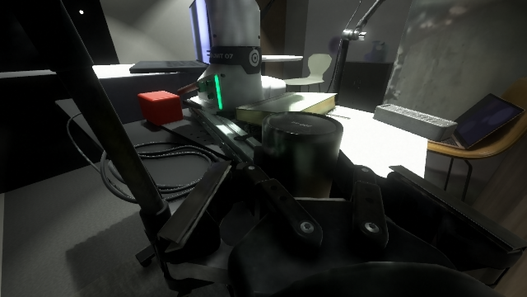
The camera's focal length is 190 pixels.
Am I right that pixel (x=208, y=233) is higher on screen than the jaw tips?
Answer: No.
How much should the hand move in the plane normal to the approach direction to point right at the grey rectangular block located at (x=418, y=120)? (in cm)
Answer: Right by 25.1 centimetres, then down by 1.7 centimetres.
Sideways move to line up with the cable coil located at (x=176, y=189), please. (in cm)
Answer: Left by 15.1 centimetres.
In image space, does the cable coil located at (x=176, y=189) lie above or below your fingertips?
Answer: Below.
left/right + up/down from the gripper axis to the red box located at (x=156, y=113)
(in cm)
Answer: Left by 29.2 centimetres, then down by 3.6 centimetres.
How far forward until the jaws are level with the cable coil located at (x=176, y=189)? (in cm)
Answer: About 6.5 centimetres.
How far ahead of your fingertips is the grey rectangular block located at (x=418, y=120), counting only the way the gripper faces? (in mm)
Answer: About 176 millimetres.
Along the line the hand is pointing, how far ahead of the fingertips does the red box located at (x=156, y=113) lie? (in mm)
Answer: About 305 millimetres.
